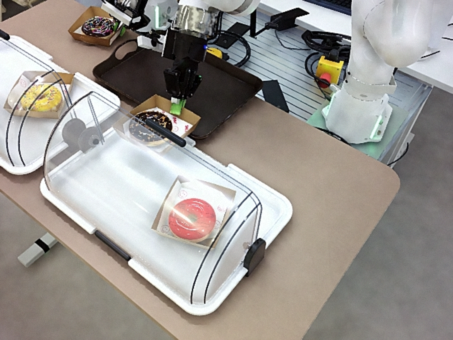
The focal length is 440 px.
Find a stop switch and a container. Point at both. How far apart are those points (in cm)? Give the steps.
Stop switch: at (326, 72), depth ≈ 134.9 cm
Container: at (159, 204), depth ≈ 71.7 cm
Offset across the image ≈ 55.2 cm
Depth offset = 134.9 - 71.7 = 63.2 cm
Total distance = √(offset across the image² + depth offset²) = √(55.2² + 63.2²) = 83.9 cm
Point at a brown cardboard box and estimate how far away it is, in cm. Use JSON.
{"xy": [163, 105], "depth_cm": 100.2}
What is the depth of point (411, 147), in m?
2.294
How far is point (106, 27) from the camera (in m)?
1.254
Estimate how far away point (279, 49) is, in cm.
151.0
